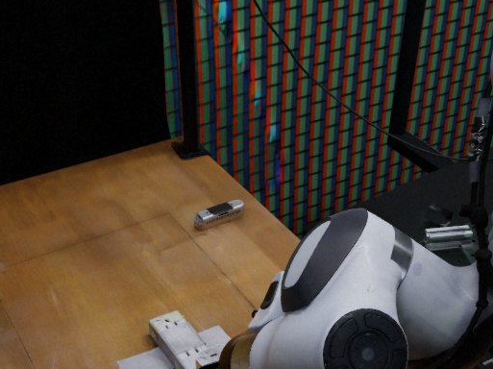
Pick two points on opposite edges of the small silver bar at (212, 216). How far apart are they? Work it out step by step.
Real size: about 8.5 cm
Opposite edges: (194, 223), (243, 206)
Size in pixels = sqrt((243 - 194)^2 + (223 - 206)^2) = 52 px
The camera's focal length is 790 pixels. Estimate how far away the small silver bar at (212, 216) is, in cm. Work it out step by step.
Depth = focal length * real size / size in pixels = 790 * 8.5 / 52 = 129.1 cm
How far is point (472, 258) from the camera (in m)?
1.128
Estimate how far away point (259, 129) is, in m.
1.731
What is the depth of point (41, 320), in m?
1.080
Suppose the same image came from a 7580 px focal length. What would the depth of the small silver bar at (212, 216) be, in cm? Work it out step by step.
Depth = focal length * real size / size in pixels = 7580 * 8.5 / 52 = 1239.0 cm
